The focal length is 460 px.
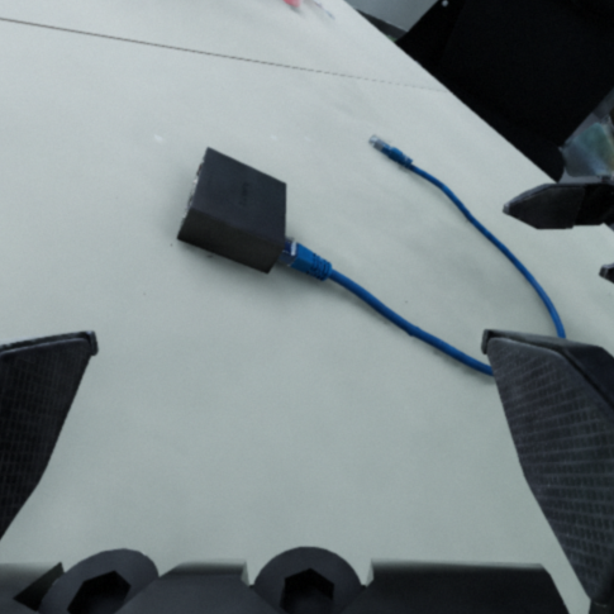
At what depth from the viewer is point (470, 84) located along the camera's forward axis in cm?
129.3

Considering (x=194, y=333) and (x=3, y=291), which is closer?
(x=3, y=291)

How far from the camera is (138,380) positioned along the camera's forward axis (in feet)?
0.50

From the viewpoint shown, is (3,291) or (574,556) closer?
(574,556)

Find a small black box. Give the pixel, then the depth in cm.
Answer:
(242,206), 21.0 cm

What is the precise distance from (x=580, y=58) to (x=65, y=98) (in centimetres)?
135.9

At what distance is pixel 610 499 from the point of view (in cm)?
5.8

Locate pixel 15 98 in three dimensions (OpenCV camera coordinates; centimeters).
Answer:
(-13.4, -9.6, 21.2)

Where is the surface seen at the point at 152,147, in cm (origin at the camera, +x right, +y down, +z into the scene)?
(-8.1, -8.3, 24.0)

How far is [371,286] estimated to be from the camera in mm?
257

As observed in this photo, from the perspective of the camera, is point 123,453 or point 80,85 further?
point 80,85

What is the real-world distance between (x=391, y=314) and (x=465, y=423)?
6.4cm

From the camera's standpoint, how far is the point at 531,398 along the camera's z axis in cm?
7.9

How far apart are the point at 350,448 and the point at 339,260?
0.12m

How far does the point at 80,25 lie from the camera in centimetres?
28.6

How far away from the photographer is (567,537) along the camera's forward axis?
0.224ft

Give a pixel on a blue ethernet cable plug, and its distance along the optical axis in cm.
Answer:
(298, 258), 22.1 cm

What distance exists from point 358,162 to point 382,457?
25.5cm

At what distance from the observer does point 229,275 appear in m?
0.21
